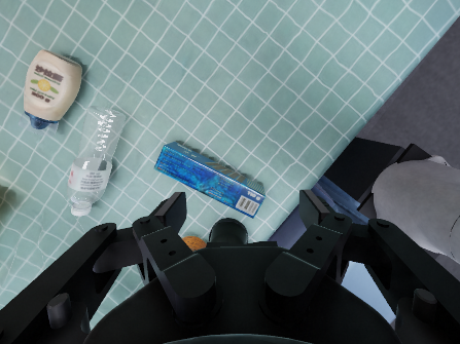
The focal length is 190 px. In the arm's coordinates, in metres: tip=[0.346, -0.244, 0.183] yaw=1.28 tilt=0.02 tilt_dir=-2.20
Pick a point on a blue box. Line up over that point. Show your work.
Blue box: pixel (253, 194)
Going straight down, the gripper lands at: (245, 147)
Gap right in the picture ≈ 0.014 m
Gap up in the picture ≈ -0.079 m
Picture right, in the arm's axes = (cos(yaw), sin(yaw)) = (cos(1.28), sin(1.28)) = (0.287, 0.958)
Picture up, in the arm's axes = (-sin(yaw), cos(yaw)) = (-0.958, 0.287)
Move = gap right * picture right + gap up * picture up = 0.014 * (0.287, 0.958) + (-0.079) * (-0.958, 0.287) = (0.080, -0.009) m
Goal = tip + move = (0.346, -0.244) + (0.080, -0.009) = (0.426, -0.253) m
Distance to move = sqrt(0.080^2 + (-0.009)^2) = 0.081 m
Lined up before the move (within 0.02 m)? 0.081 >= 0.02, so no
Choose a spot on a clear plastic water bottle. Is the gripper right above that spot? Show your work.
Clear plastic water bottle: pixel (84, 175)
Going straight down, the gripper lands at: (245, 147)
Gap right in the picture ≈ -0.285 m
Gap up in the picture ≈ -0.036 m
Picture right, in the arm's axes = (cos(yaw), sin(yaw)) = (cos(1.28), sin(1.28)) = (0.287, 0.958)
Picture up, in the arm's axes = (-sin(yaw), cos(yaw)) = (-0.958, 0.287)
Move = gap right * picture right + gap up * picture up = -0.285 * (0.287, 0.958) + (-0.036) * (-0.958, 0.287) = (-0.047, -0.283) m
Goal = tip + move = (0.346, -0.244) + (-0.047, -0.283) = (0.299, -0.527) m
Distance to move = sqrt((-0.047)^2 + (-0.283)^2) = 0.287 m
Lined up (within 0.02 m)? 0.287 >= 0.02, so no
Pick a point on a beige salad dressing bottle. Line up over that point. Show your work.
Beige salad dressing bottle: pixel (52, 70)
Going straight down, the gripper lands at: (245, 147)
Gap right in the picture ≈ -0.326 m
Gap up in the picture ≈ 0.146 m
Picture right, in the arm's axes = (cos(yaw), sin(yaw)) = (cos(1.28), sin(1.28)) = (0.287, 0.958)
Picture up, in the arm's axes = (-sin(yaw), cos(yaw)) = (-0.958, 0.287)
Move = gap right * picture right + gap up * picture up = -0.326 * (0.287, 0.958) + 0.146 * (-0.958, 0.287) = (-0.233, -0.270) m
Goal = tip + move = (0.346, -0.244) + (-0.233, -0.270) = (0.113, -0.514) m
Distance to move = sqrt((-0.233)^2 + (-0.270)^2) = 0.357 m
Lined up before the move (within 0.02 m)? 0.357 >= 0.02, so no
